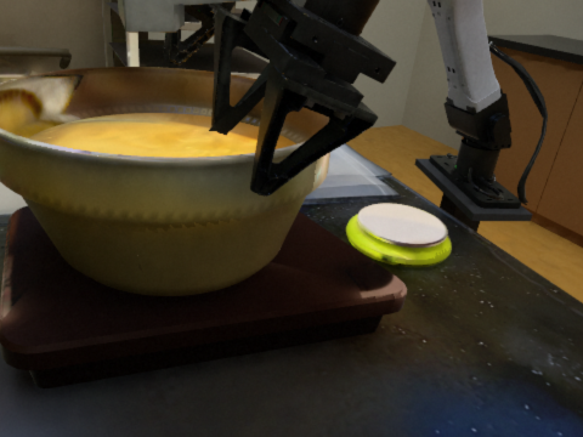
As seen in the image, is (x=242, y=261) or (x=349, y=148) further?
(x=349, y=148)

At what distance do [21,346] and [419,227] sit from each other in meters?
0.486

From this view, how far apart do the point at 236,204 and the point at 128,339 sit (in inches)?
5.65

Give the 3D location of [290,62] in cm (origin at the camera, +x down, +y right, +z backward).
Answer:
(-7.3, 0.0, -24.2)

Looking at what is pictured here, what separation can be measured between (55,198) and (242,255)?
152mm

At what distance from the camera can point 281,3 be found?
0.853ft

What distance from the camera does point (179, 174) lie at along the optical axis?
328mm

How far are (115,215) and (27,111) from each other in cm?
23.0

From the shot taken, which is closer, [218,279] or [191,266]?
[191,266]

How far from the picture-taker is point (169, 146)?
1.617 feet

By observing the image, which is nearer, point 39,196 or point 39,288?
point 39,196

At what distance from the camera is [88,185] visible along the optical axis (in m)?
0.328

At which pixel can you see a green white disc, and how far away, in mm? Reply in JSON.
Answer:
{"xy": [391, 231], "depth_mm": 660}

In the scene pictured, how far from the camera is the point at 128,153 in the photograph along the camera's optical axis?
1.522 feet

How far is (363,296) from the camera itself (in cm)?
47.5

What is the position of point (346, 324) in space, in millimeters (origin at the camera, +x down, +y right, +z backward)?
(103, 53, -502)

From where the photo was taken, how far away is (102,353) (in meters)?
0.392

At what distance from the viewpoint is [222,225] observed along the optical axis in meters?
0.376
